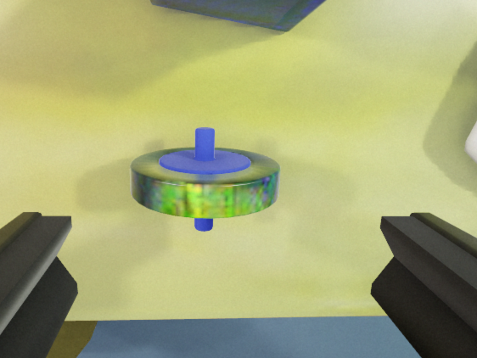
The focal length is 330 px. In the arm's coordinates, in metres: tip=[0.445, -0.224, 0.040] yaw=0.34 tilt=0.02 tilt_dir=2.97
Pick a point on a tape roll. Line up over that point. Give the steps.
Tape roll: at (200, 180)
Where the gripper would land: (217, 211)
Error right in the image ≈ -0.006 m
Error up in the image ≈ 0.008 m
Image right, in the arm's axes = (cos(yaw), sin(yaw)) = (cos(0.34), sin(0.34)) = (0.943, 0.333)
Image up, in the arm's axes = (-sin(yaw), cos(yaw)) = (-0.333, 0.943)
Move = error right × image right + error up × image up = -0.006 × (0.943, 0.333) + 0.008 × (-0.333, 0.943) = (-0.008, 0.006) m
Goal = tip + move = (0.445, -0.224) + (-0.008, 0.006) = (0.437, -0.218) m
Length of the move = √((-0.008)² + 0.006²) = 0.010 m
Lined up before moving (within 0.02 m)? 0.010 < 0.02, so yes
